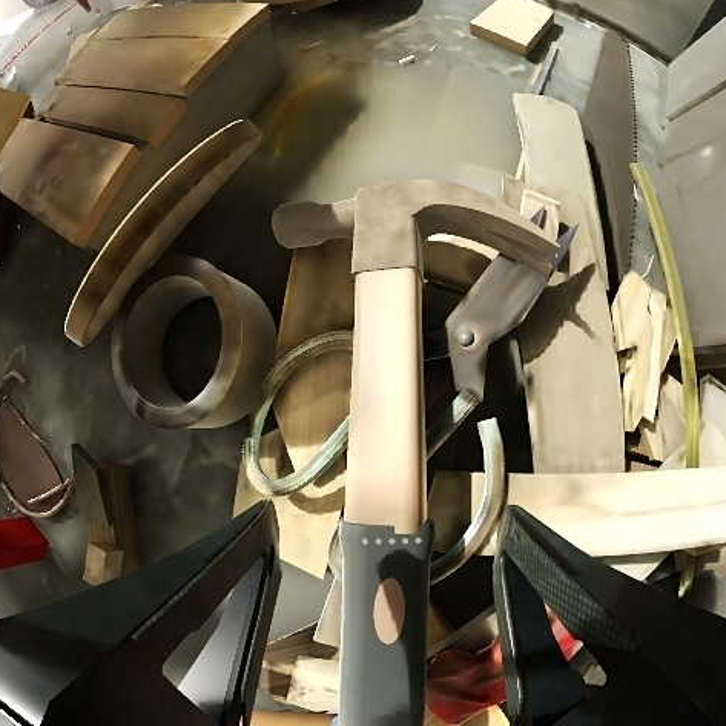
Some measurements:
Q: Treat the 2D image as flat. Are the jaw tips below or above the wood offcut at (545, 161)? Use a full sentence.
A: In the 2D image, the jaw tips are below the wood offcut at (545, 161).
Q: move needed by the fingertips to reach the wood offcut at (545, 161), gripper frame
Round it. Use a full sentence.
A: The fingertips will meet the wood offcut at (545, 161) after a gripper-frame move of 11 cm right, 13 cm up and 17 cm forward.
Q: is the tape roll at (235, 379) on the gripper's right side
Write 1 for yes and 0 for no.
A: 0
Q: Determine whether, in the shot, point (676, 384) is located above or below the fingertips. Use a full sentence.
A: In the shot, point (676, 384) is above the fingertips.
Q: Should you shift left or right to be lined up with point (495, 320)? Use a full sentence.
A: To grasp point (495, 320), the jaws have to slide right.
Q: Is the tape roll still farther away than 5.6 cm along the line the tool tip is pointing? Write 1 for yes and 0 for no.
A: 1
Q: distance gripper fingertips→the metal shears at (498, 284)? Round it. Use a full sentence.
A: The metal shears at (498, 284) sit 13 cm from the gripper's fingertips.
